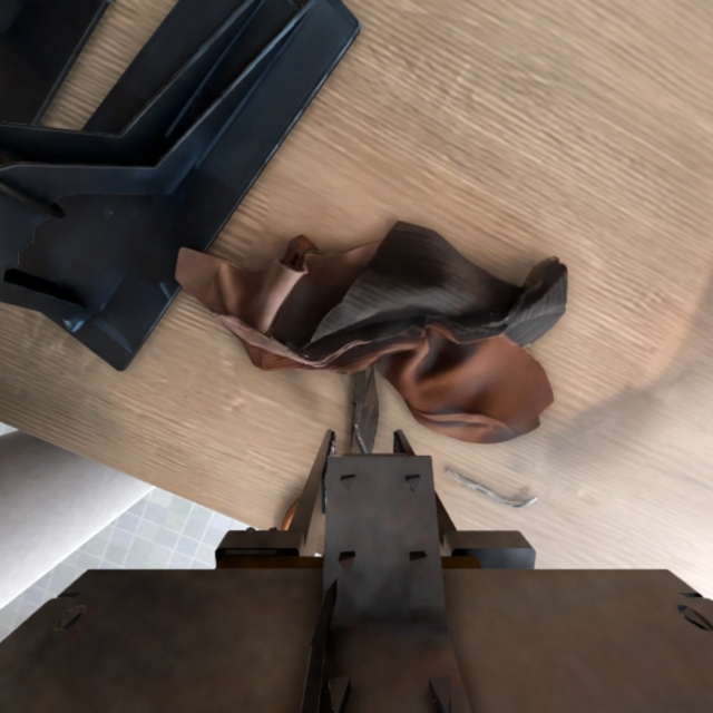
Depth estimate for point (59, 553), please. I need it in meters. 0.223 m
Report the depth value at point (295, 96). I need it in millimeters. 147 mm
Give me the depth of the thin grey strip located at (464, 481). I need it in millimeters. 185 mm
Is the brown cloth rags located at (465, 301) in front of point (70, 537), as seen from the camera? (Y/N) Y
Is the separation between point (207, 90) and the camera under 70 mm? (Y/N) N
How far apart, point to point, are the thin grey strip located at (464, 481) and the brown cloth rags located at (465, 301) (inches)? 6.0 in
